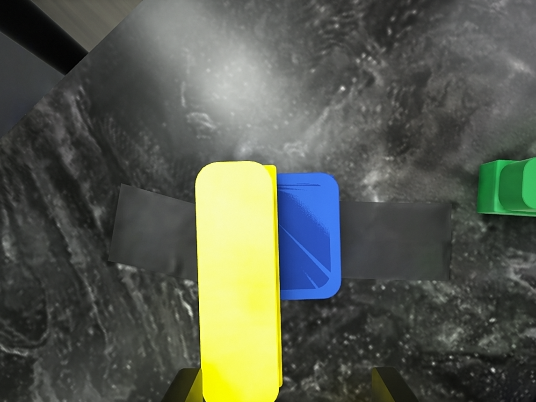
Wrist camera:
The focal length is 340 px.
alignment offset from the gripper axis to the long yellow block at pixel x=232, y=316 - Left by 0.020 m, up by 0.017 m
the green block at pixel x=531, y=180 separation from fingertips - 0.174 m
Vertical direction from the tool axis to the spot at pixel x=243, y=262 in wrist view - Up
Wrist-cam up/down from the tool axis toward the spot at pixel x=392, y=102 - Up
jaw tips to the long yellow block at pixel x=232, y=316 forward along the tool axis - 0.025 m
